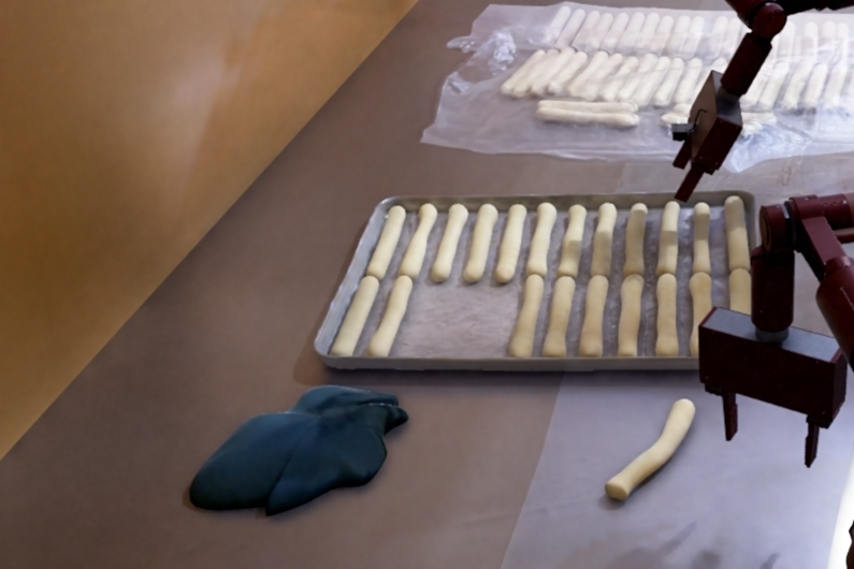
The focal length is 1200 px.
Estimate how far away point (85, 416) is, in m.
1.742
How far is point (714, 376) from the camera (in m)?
1.378
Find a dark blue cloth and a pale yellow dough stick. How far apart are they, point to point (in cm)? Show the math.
Dark blue cloth: at (343, 455), depth ≈ 156.8 cm
Pale yellow dough stick: at (632, 472), depth ≈ 149.9 cm
Offset in the image plane ≈ 37.4 cm
Depth offset = 156.8 - 149.9 = 6.9 cm
Total distance = √(offset in the image plane² + depth offset²) = √(37.4² + 6.9²) = 38.0 cm
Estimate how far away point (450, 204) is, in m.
2.114
